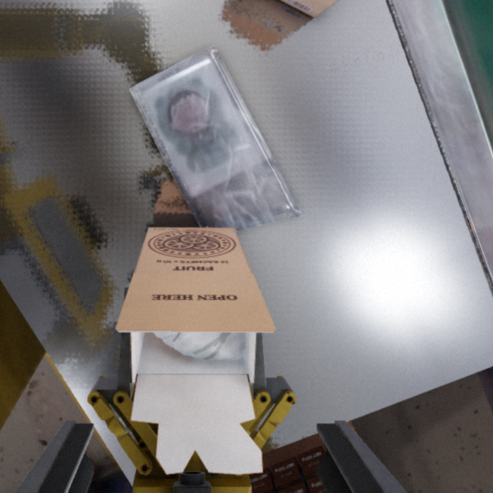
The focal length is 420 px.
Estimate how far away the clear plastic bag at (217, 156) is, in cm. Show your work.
Real size ≈ 15.7 cm
Edges: (170, 66), (254, 226)
Size in the image = √((254 − 170)² + (226 − 66)²) = 181 px
Depth = focal length × real size / size in the image = 420 × 15.7 / 181 = 36.4 cm
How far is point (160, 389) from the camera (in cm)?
25.8
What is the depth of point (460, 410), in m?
1.289
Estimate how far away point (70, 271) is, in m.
0.391
